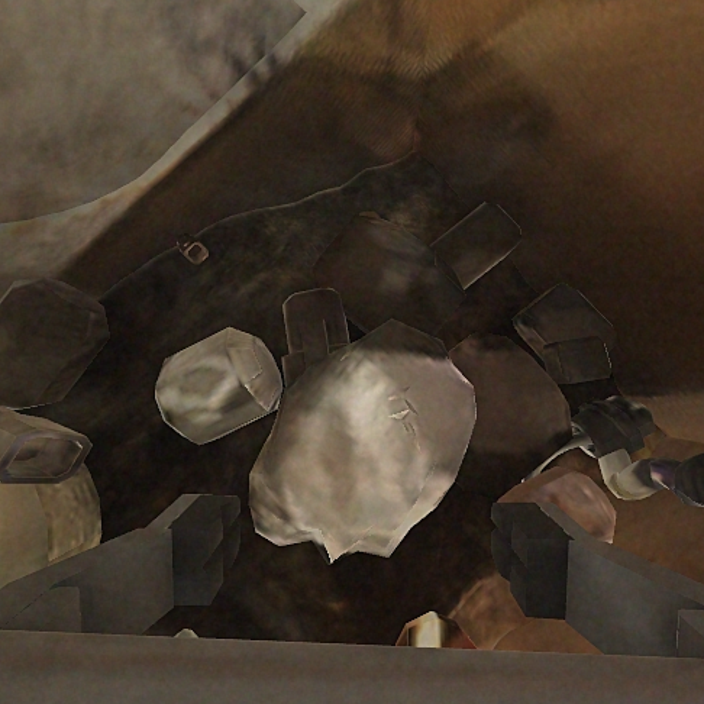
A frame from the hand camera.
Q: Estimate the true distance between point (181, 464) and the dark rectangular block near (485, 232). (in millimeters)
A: 194 millimetres
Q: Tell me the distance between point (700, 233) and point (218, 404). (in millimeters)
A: 170 millimetres
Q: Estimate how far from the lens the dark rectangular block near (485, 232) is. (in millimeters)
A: 166 millimetres
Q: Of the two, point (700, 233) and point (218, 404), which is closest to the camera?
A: Point (218, 404)
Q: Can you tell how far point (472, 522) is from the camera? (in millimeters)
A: 155 millimetres
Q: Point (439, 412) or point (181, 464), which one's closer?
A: Point (439, 412)
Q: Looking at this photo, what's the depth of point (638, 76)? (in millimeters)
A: 92 millimetres
